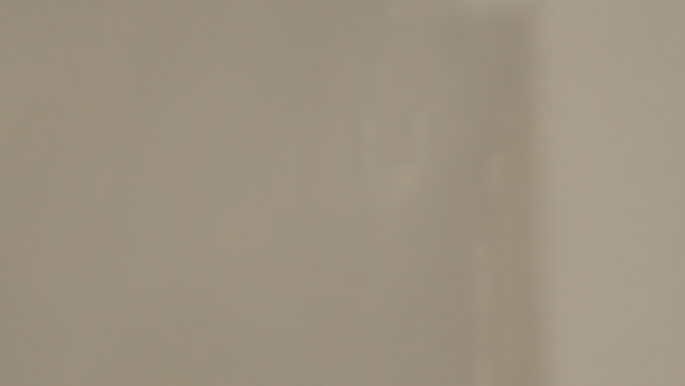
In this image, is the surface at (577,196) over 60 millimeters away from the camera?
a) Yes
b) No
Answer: a
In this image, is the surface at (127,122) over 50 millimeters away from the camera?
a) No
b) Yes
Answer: b
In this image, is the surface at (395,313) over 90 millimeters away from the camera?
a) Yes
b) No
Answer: a
